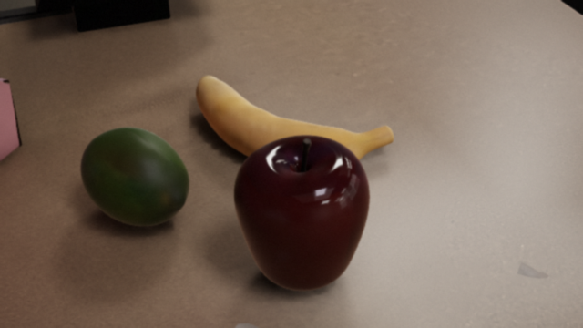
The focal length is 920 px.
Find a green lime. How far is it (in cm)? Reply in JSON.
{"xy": [134, 188], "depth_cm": 55.0}
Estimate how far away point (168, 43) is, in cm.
81.7
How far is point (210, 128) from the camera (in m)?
0.69
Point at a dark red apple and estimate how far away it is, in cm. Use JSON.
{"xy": [279, 199], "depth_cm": 48.1}
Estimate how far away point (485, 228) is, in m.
0.57
